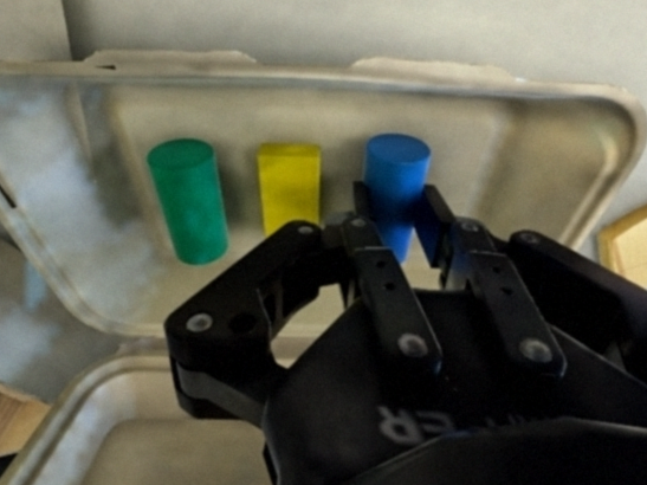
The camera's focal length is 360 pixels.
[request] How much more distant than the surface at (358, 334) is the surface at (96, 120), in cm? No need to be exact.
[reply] 7 cm
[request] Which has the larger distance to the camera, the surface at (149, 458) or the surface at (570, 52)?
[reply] The surface at (149, 458)
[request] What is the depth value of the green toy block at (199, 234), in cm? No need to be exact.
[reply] 17 cm
